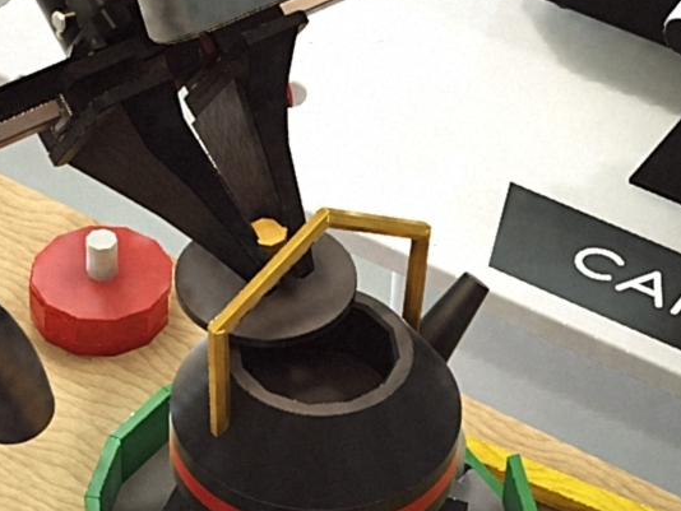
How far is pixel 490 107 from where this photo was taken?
138.4cm

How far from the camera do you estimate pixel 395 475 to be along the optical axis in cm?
90.6

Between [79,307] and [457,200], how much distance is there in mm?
265

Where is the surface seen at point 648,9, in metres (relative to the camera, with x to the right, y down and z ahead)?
(0.158, -0.126, 1.404)

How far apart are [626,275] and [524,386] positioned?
239 mm

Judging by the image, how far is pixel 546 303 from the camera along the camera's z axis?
1276 mm

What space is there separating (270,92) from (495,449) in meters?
0.234

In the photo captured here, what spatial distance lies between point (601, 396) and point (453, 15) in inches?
8.83

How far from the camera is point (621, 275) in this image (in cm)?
129.1

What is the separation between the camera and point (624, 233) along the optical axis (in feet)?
4.311

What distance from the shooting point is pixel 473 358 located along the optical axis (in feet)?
5.019

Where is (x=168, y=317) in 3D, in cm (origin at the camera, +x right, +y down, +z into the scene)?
(-7.2, 2.6, 115.6)

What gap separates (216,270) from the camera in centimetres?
92.9

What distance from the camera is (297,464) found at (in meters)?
0.898

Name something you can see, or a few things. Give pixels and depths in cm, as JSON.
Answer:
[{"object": "red round container", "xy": [120, 338], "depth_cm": 113.1}, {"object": "kettle", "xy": [268, 435], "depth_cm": 89.9}]

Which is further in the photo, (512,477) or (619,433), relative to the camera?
(619,433)

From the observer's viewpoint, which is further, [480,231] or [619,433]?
[619,433]

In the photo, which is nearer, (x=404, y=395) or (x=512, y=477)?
(x=404, y=395)
